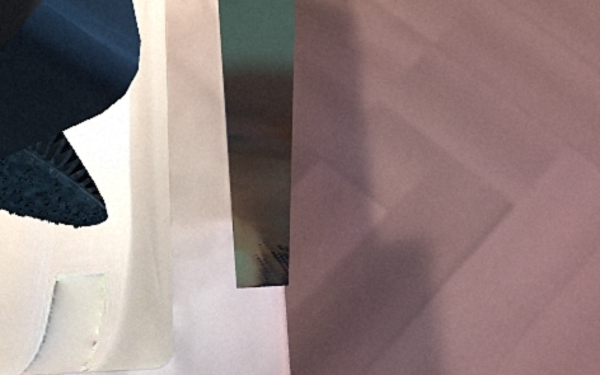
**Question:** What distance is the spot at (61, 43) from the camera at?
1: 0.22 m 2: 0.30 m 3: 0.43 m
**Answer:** 1

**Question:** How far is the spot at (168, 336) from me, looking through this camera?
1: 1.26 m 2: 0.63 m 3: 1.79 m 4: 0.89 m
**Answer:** 1

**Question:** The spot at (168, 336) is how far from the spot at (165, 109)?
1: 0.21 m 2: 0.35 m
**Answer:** 1

